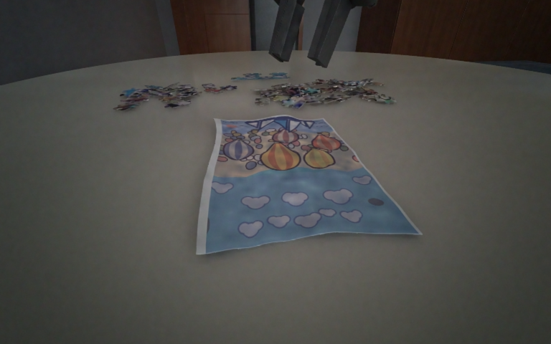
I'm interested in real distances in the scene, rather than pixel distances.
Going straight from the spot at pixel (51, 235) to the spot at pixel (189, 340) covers 3.2 inches.
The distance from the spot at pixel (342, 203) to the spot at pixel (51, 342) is 4.4 inches.
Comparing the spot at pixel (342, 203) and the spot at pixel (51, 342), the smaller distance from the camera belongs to the spot at pixel (51, 342).
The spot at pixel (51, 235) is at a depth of 4.2 inches.
